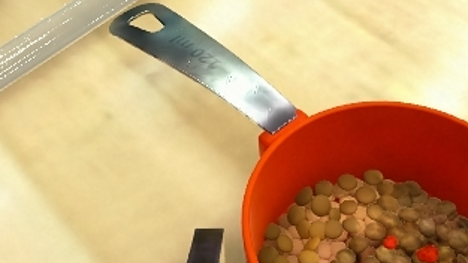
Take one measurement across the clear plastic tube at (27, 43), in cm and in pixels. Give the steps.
Real size ≈ 1.3 cm
Edge pixels: (21, 33), (40, 64)
Size in the image = √((40 − 21)² + (64 − 33)²) = 36 px
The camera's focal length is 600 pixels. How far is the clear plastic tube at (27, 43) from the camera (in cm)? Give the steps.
Depth = focal length × real size / size in the image = 600 × 1.3 / 36 = 21.7 cm
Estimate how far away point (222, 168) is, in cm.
19.4
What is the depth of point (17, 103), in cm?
21.1
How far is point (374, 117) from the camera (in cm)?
16.4
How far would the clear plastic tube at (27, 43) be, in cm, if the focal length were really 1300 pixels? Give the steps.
Depth = focal length × real size / size in the image = 1300 × 1.3 / 36 = 46.9 cm
